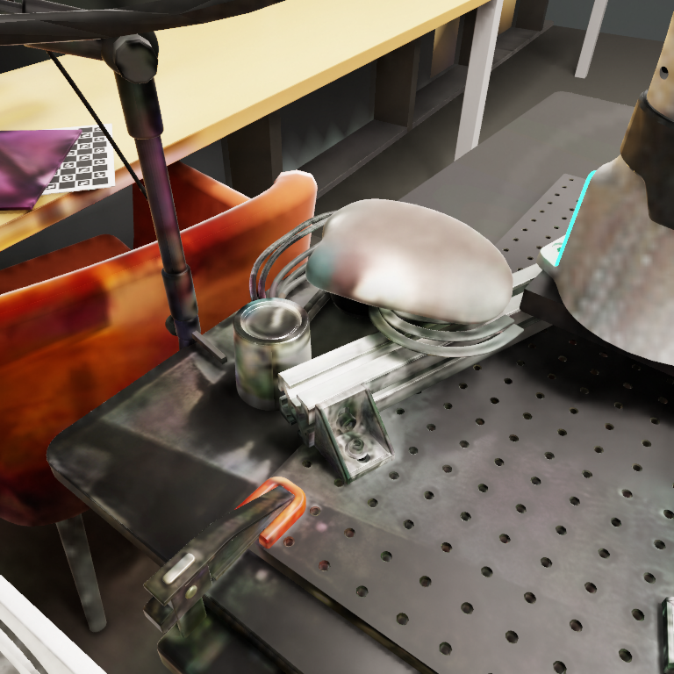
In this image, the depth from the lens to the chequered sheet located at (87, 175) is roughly 75 cm.
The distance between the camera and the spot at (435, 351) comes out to 39 cm.
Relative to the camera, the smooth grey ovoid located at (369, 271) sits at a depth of 42 cm.
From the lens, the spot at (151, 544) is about 35 cm away.
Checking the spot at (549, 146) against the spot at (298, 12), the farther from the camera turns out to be the spot at (298, 12).
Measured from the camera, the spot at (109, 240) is 121 cm away.
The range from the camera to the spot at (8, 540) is 118 cm.
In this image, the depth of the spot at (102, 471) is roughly 39 cm.
